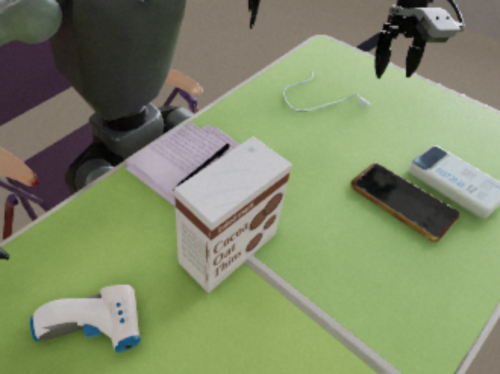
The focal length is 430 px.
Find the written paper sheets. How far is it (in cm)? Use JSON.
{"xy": [153, 161], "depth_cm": 79.0}
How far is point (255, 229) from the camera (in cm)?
60.4
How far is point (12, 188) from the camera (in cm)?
99.5
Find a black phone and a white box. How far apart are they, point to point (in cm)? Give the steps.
Black phone: at (428, 214), depth ≈ 69.4 cm
White box: at (244, 185), depth ≈ 52.9 cm
Difference in the image plane ≈ 30.6 cm
Depth difference = 69.4 - 52.9 = 16.5 cm
Distance = √(difference in the image plane² + depth difference²) = √(30.6² + 16.5²) = 34.8 cm
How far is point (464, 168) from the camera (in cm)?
73.3
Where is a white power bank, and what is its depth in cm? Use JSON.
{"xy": [471, 188], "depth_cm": 70.6}
